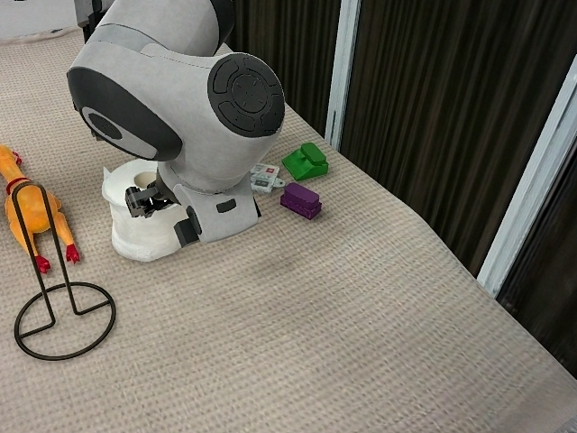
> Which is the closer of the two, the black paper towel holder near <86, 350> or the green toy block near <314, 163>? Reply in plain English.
From the camera's viewpoint, the closer of the black paper towel holder near <86, 350> and the green toy block near <314, 163> is the black paper towel holder.
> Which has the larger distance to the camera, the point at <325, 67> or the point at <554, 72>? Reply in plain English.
Between the point at <325, 67> and the point at <554, 72>, the object deeper in the scene is the point at <325, 67>.
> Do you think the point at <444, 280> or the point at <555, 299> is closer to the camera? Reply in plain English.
In the depth comparison of the point at <444, 280> and the point at <555, 299>, the closer one is the point at <444, 280>.
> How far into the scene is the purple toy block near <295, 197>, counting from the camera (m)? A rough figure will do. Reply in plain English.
The z-distance from the camera to the purple toy block near <295, 197> is 0.90 metres.
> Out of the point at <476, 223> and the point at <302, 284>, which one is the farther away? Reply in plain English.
As for the point at <476, 223> and the point at <302, 284>, the farther away is the point at <476, 223>.
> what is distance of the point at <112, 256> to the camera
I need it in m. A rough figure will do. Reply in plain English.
From the viewpoint of this photo, the point at <112, 256> is 0.82 metres away.
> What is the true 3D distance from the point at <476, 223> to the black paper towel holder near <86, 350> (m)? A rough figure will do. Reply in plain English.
Straight-line distance, the point at <476, 223> to the black paper towel holder near <86, 350>: 0.83 metres.
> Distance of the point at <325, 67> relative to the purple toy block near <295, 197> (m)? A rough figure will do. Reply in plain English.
The purple toy block near <295, 197> and the point at <325, 67> sit about 0.66 metres from each other.
